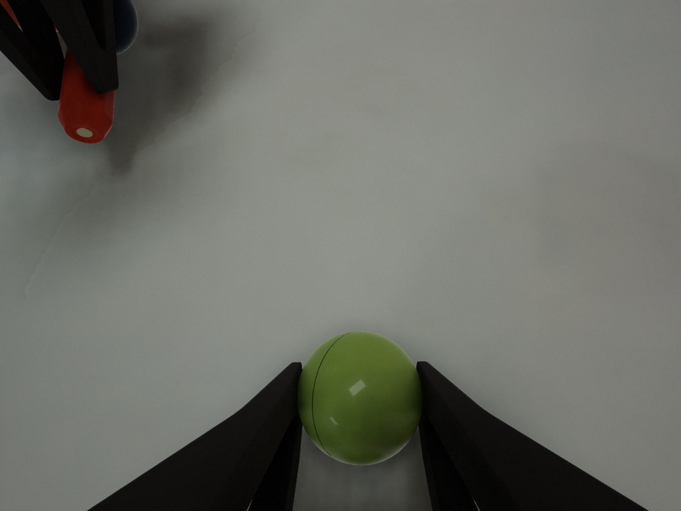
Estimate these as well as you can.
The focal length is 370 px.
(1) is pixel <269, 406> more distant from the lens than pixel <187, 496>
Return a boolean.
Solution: True
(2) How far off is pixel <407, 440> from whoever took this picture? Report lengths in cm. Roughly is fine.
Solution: ~9 centimetres
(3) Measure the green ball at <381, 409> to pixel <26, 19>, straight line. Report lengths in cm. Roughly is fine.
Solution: ~19 centimetres
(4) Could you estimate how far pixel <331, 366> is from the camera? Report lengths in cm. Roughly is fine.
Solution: ~9 centimetres
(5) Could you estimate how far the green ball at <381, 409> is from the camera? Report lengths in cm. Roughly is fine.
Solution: ~9 centimetres
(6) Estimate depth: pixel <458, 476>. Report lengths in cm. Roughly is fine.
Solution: ~9 centimetres
